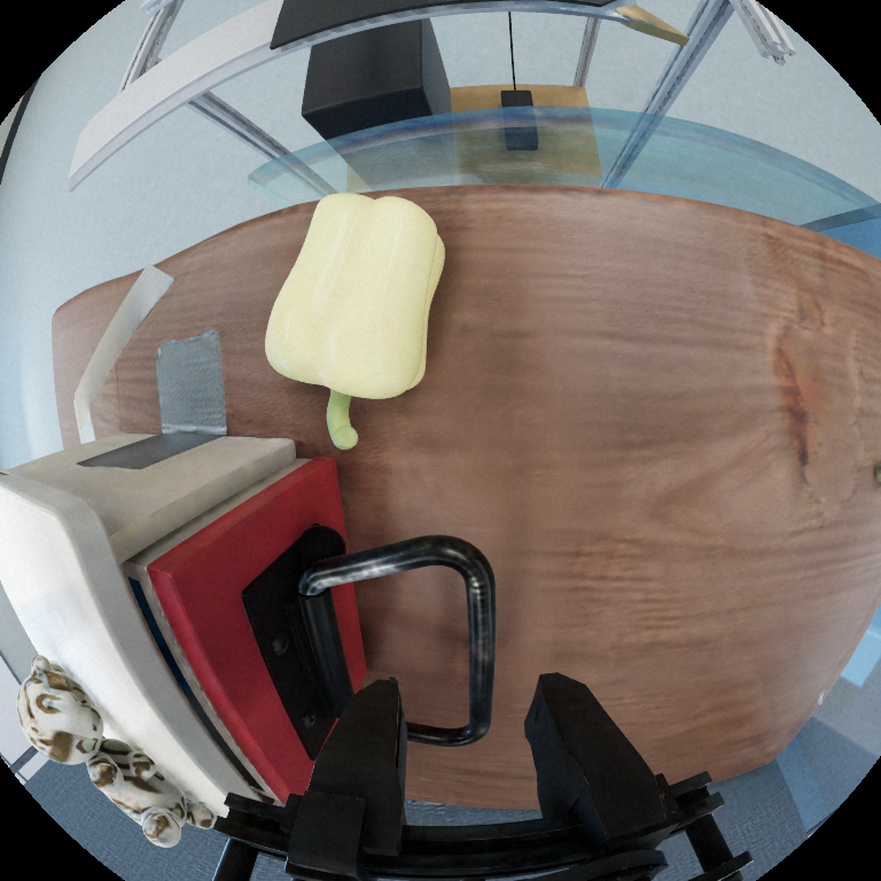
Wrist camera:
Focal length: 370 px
<question>Is the yellow bell pepper at pixel (347,282) on the left or right of the gripper as seen in the photo?</question>
<answer>Left.</answer>
<question>image from the wrist: is it up or down to get on pixel (355,234)</question>
<answer>Nudge it up.</answer>
<question>how far to pixel (611,415) from the fingertips</question>
<answer>Roughly 99 mm.</answer>
<question>What forward distance along the approach axis separates the fingertips from the yellow bell pepper at pixel (347,282)?</question>
<answer>Close to 23 mm.</answer>
<question>From the tips of the fingers, how far is it to pixel (348,570)?</question>
<answer>Distance is 49 mm.</answer>
